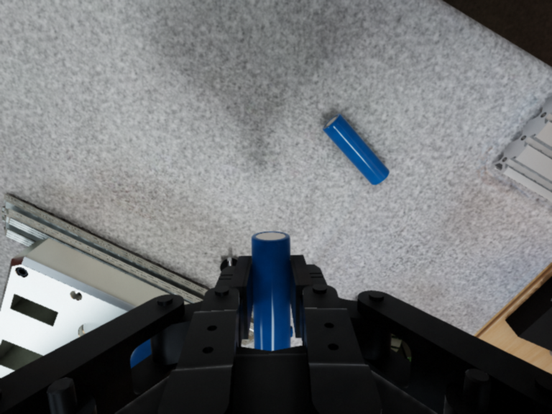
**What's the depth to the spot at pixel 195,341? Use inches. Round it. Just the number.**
3

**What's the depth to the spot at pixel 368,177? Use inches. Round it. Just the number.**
10

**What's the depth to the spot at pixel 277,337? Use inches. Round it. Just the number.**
6

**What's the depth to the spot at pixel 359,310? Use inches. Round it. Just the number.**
4

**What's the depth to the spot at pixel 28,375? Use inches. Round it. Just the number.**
3

